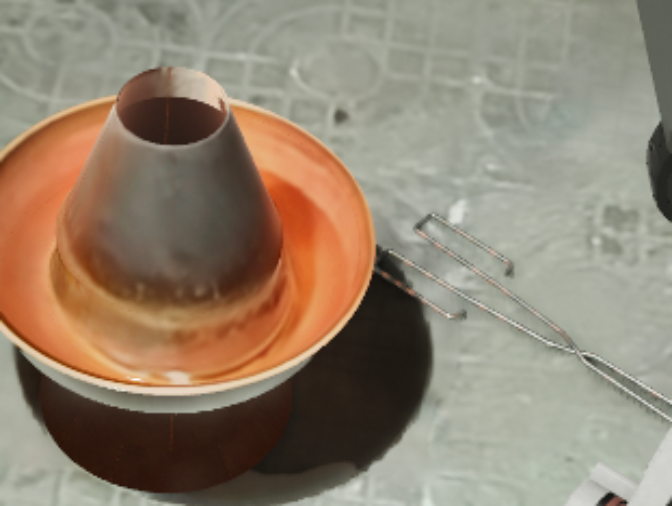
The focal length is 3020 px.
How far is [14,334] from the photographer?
2.31 meters

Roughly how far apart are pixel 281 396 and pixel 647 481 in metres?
0.70

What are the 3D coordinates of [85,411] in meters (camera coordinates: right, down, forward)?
(-0.204, 0.130, 2.473)

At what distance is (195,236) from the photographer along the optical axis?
90.38 inches

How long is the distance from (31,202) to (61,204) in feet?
0.24

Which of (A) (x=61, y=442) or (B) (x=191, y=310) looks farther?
(A) (x=61, y=442)

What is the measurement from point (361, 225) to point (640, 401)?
0.31 m

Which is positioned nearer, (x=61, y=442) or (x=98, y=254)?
(x=98, y=254)

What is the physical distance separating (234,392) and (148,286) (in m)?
0.10

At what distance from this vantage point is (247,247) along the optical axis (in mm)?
2330

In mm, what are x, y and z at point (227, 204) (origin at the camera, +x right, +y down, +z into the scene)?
(-82, -37, 2299)

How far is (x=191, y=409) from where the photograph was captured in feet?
7.64

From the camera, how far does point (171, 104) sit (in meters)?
2.37

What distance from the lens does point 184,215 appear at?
228.4 cm

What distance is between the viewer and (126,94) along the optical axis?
231.7 centimetres

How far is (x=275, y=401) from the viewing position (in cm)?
251.6
